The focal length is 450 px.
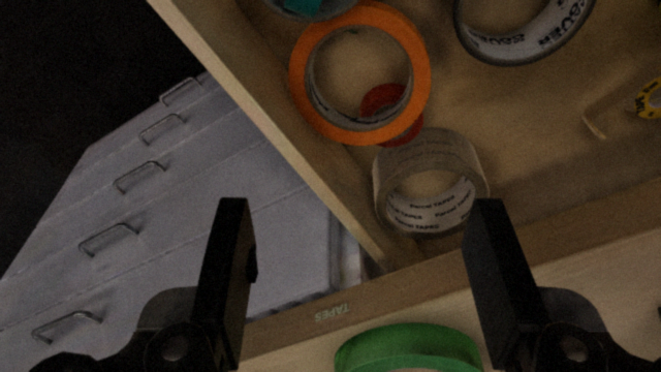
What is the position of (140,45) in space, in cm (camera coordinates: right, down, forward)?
(-47.3, -34.9, 111.5)

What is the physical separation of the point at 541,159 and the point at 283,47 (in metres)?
0.262

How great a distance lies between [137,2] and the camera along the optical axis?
3.423 ft

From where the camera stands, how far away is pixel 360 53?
35.3 centimetres

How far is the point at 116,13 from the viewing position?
1061 mm

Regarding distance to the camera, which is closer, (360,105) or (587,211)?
(587,211)

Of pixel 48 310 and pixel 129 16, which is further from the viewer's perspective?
pixel 129 16

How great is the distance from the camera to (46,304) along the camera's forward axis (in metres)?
0.672

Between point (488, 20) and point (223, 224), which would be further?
point (488, 20)

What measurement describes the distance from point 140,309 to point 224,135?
304mm

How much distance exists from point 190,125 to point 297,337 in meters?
0.589

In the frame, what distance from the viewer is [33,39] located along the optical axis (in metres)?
1.106

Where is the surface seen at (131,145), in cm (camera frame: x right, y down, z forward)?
(-43.2, -8.9, 97.1)

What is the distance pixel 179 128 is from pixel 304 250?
0.543m

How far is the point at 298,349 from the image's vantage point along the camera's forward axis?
36.0cm

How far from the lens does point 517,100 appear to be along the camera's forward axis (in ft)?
1.248

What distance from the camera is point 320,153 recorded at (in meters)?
0.356
